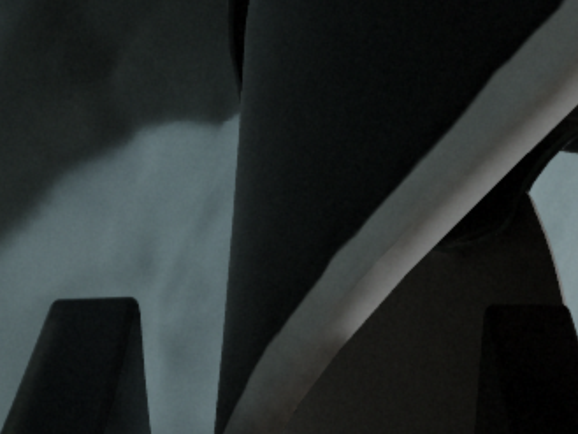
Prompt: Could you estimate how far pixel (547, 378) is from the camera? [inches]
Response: 3.5 in.

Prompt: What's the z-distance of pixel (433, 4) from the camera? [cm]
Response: 9.3 cm.

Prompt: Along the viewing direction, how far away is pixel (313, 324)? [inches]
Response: 3.3 in.

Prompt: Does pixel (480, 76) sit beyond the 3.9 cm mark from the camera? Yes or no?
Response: Yes.

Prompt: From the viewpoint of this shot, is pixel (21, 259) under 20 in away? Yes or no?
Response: Yes.

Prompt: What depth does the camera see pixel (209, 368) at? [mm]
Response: 277 mm.

